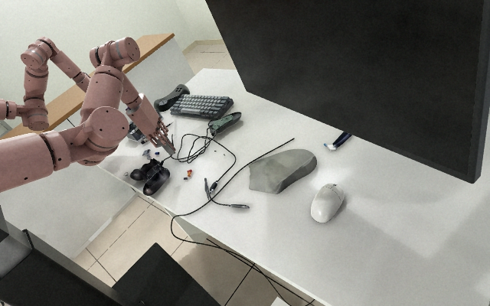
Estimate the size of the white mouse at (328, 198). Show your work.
Physical size ~ 9.8 cm
Opposite edges: (315, 221), (337, 184)
Size in the image = sqrt((337 - 315)**2 + (221 - 184)**2) = 43 px
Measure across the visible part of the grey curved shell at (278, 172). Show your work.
Physical size ~ 19.4 cm
Opposite edges: (249, 183), (316, 159)
Size in the image = sqrt((316 - 249)**2 + (183 - 159)**2) = 71 px
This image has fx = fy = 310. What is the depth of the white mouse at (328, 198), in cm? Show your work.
Depth = focal length * physical size / size in the image = 310 * 9.8 / 43 = 70.7 cm
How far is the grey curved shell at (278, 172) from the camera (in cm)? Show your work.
Depth = focal length * physical size / size in the image = 310 * 19.4 / 71 = 84.7 cm
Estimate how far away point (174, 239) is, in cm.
190.4
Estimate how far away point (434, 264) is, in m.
0.554
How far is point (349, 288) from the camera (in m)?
0.579
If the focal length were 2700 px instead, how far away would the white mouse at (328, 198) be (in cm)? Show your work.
Depth = focal length * physical size / size in the image = 2700 * 9.8 / 43 = 615.3 cm
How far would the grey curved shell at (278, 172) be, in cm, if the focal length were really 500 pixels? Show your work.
Depth = focal length * physical size / size in the image = 500 * 19.4 / 71 = 136.6 cm
